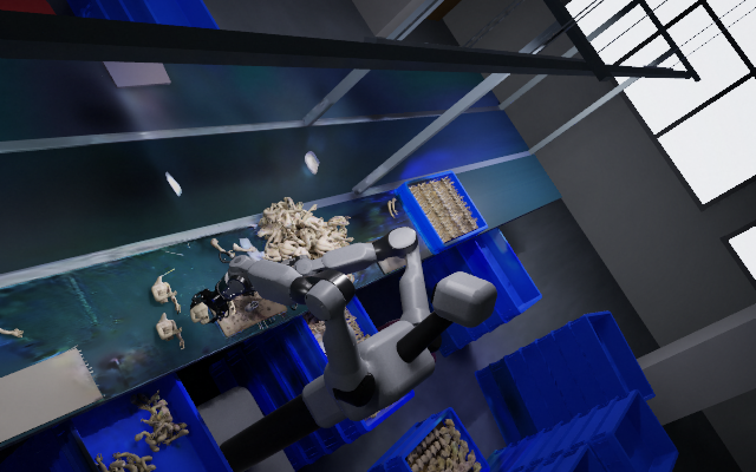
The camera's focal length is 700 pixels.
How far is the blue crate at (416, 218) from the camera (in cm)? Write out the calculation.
Actual size: about 39.8 cm
Edges: (421, 178), (461, 242)
Size in pixels = sqrt((461 - 421)^2 + (242 - 178)^2) = 75 px
Distance from the camera = focal length * actual size / size in pixels = 700 * 39.8 / 75 = 371.5 cm
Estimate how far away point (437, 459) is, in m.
3.508
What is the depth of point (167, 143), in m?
2.596
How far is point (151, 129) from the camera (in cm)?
256.7
